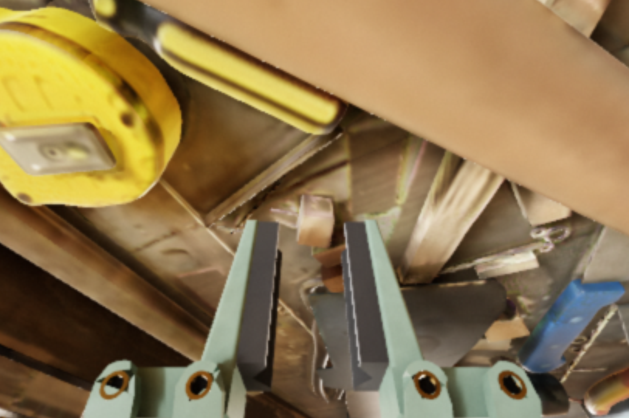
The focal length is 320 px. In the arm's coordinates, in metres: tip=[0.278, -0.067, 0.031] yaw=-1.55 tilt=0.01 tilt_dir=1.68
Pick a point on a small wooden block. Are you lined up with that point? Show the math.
Small wooden block: at (318, 223)
Spot straight below the gripper: (311, 224)
Offset right in the picture ≈ 0.003 m
Offset up in the picture ≈ 0.001 m
Picture right, in the arm's axes = (cos(yaw), sin(yaw)) = (cos(-1.55), sin(-1.55)) = (0.021, -1.000)
Picture up, in the arm's axes = (-sin(yaw), cos(yaw)) = (1.000, 0.021)
Move = offset right × picture right + offset up × picture up = 0.003 × (0.021, -1.000) + 0.001 × (1.000, 0.021) = (0.001, -0.003) m
Target = tip + move = (0.278, -0.067) + (0.001, -0.003) = (0.279, -0.070) m
Length of the move = √(0.001² + (-0.003)²) = 0.003 m
Lined up (within 0.02 m)? 0.003 < 0.02, so yes
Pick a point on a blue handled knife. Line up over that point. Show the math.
Blue handled knife: at (555, 333)
Spot straight below the gripper: (311, 224)
Offset right in the picture ≈ 0.152 m
Offset up in the picture ≈ -0.101 m
Picture right, in the arm's axes = (cos(yaw), sin(yaw)) = (cos(-1.55), sin(-1.55)) = (0.021, -1.000)
Picture up, in the arm's axes = (-sin(yaw), cos(yaw)) = (1.000, 0.021)
Move = offset right × picture right + offset up × picture up = 0.152 × (0.021, -1.000) + (-0.101) × (1.000, 0.021) = (-0.098, -0.154) m
Target = tip + move = (0.278, -0.067) + (-0.098, -0.154) = (0.180, -0.221) m
Length of the move = √((-0.098)² + (-0.154)²) = 0.183 m
Lined up before moving (within 0.02 m)? 0.183 ≥ 0.02, so no
